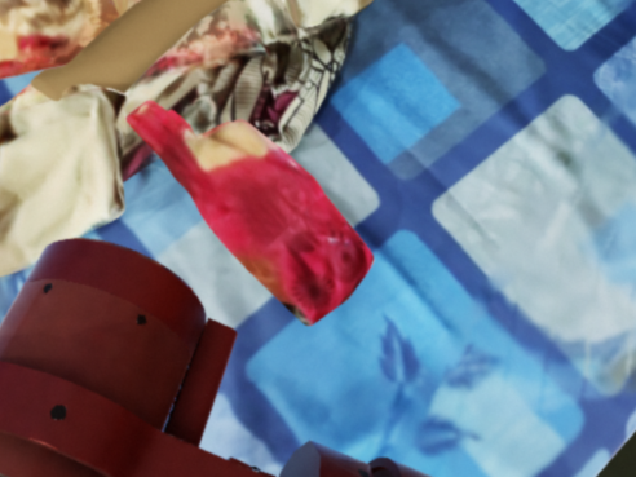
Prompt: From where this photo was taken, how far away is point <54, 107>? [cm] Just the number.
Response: 57.2

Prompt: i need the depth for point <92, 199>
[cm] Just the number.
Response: 55.4

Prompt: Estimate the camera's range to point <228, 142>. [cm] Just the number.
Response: 52.1

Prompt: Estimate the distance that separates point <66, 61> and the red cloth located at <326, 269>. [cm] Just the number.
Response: 26.8

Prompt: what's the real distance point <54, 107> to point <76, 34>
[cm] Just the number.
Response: 6.7

